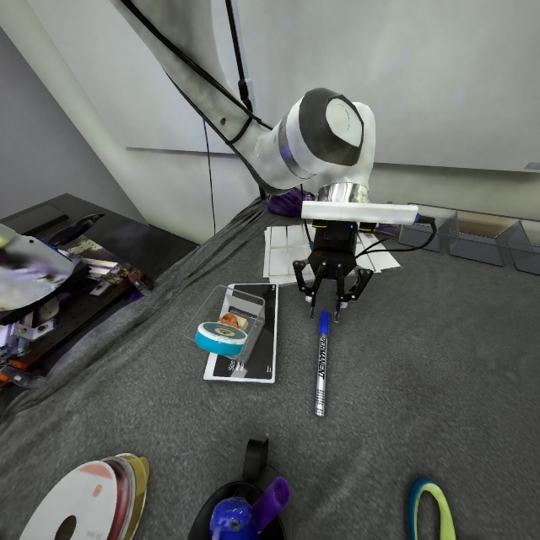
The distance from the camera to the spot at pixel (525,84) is 11.6 inches.
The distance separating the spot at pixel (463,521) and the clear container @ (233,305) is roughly 14.9 inches.
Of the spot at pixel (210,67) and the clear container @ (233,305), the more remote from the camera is the clear container @ (233,305).
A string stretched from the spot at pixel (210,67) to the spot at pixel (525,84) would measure 20.9 inches.
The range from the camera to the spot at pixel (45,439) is 10.5 inches.
